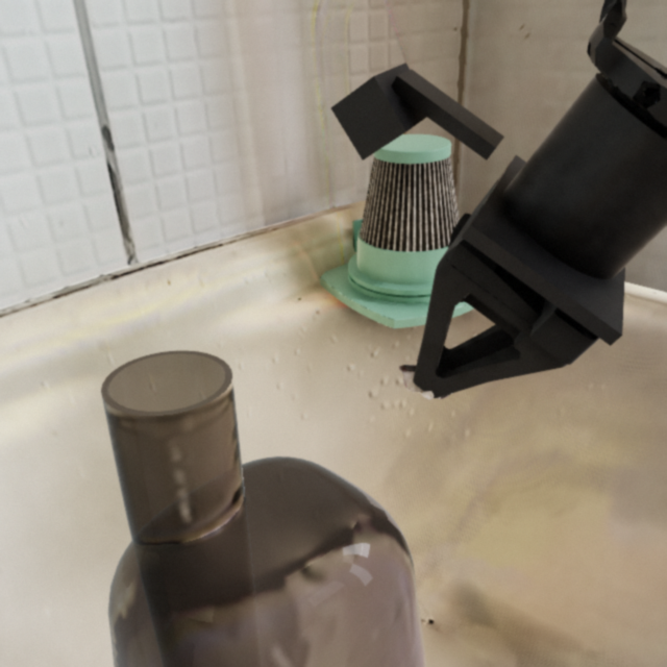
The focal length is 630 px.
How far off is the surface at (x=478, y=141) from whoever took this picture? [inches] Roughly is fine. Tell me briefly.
Looks like 10 inches.
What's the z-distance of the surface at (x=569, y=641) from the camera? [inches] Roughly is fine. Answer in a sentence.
I'd say 16 inches.
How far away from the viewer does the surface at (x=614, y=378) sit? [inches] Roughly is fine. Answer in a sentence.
I'd say 15 inches.
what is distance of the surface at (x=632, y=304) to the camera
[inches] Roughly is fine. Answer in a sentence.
That's 15 inches.
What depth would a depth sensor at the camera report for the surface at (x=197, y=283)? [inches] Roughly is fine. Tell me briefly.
15 inches from the camera.
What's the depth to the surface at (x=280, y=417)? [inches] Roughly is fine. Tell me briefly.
Approximately 17 inches.
